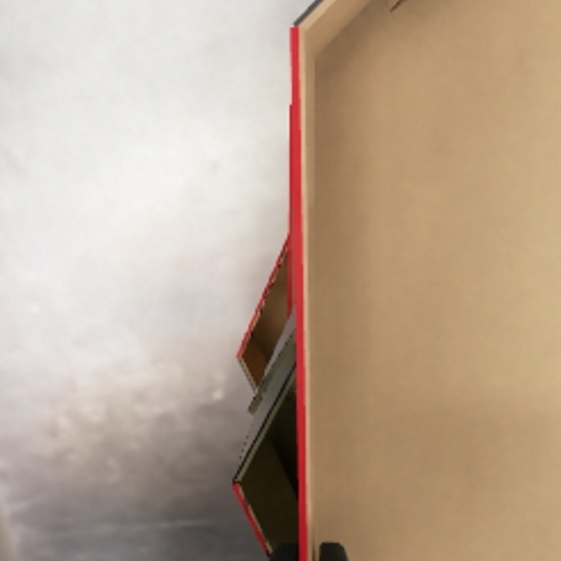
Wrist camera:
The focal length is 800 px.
In this image, the depth of point (158, 331) is roughly 0.289 m.
The depth of point (400, 206) is 0.130 m.
The distance from the camera to point (391, 397) is 0.135 m.
From the look of it, point (464, 523) is 0.139 m from the camera.
Comparing how far point (60, 231) and point (498, 491) are from the camera, the farther is point (60, 231).
